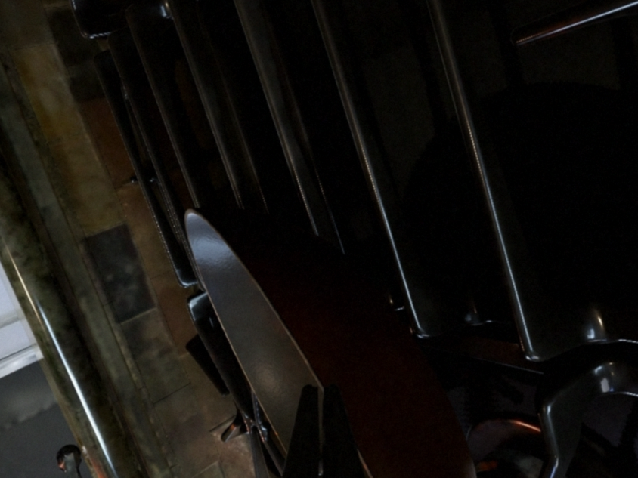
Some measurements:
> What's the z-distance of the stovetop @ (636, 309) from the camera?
around 170 millimetres
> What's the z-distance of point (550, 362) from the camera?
around 192 millimetres
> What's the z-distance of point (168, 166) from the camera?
around 519 millimetres
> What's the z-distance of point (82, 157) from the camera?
around 539 millimetres
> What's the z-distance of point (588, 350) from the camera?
around 187 millimetres
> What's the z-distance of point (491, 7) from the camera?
around 196 millimetres
